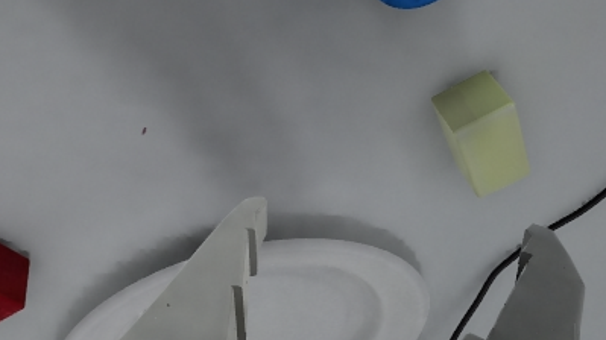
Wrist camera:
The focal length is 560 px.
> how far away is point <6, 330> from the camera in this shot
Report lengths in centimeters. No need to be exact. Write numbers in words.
twenty-two centimetres
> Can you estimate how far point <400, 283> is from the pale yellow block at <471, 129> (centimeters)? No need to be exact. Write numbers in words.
nine centimetres
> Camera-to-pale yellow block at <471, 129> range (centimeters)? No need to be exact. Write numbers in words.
eighteen centimetres
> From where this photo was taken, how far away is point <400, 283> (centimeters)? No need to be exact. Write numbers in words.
twenty-five centimetres
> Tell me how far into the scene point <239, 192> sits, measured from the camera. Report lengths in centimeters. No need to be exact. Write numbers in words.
twenty centimetres
